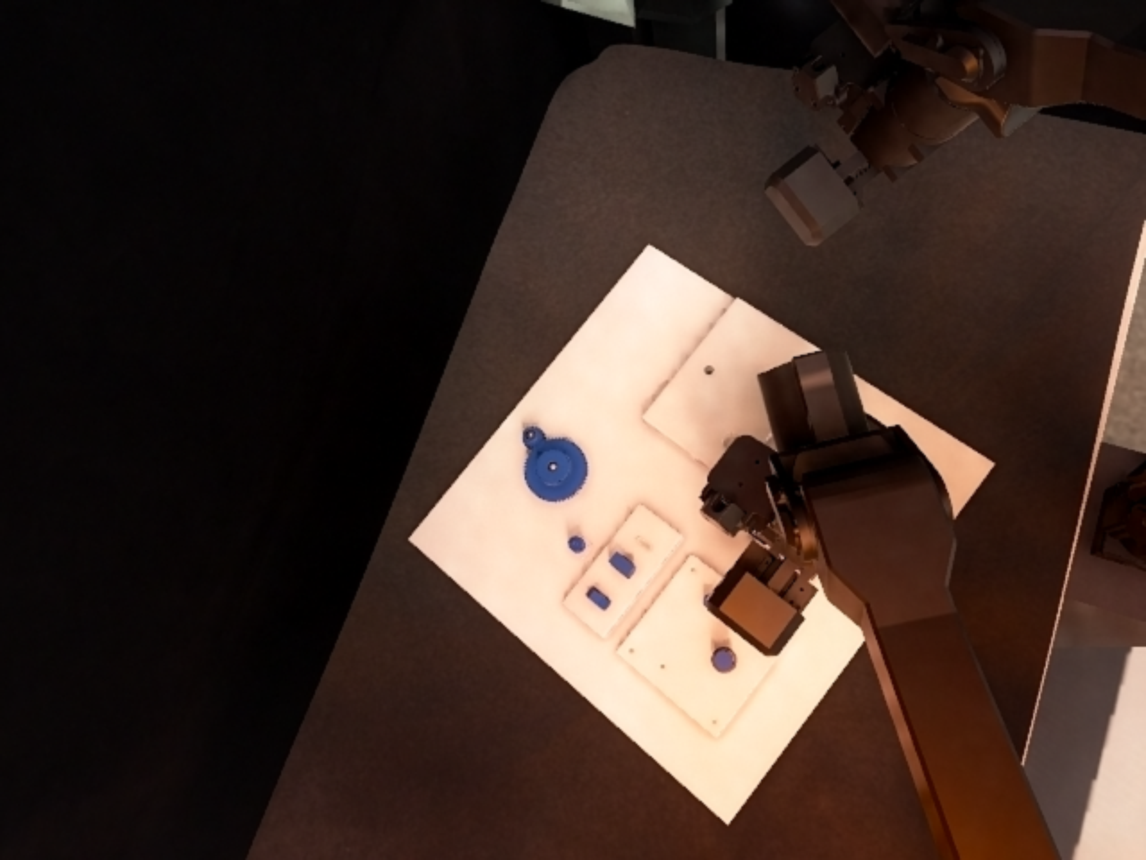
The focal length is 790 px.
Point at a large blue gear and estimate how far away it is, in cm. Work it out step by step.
Position in the image: (545, 481)
Edge pixels: (526, 485), (585, 455)
Span in the image = √((585 - 526)² + (485 - 455)²) = 66 px
Actual span ≈ 6.3 cm
Distance from the camera = focal length × actual span / span in the image = 790 × 6.3 / 66 = 75.4 cm
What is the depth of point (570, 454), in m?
0.75
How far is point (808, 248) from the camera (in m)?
0.78
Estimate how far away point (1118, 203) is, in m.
0.73
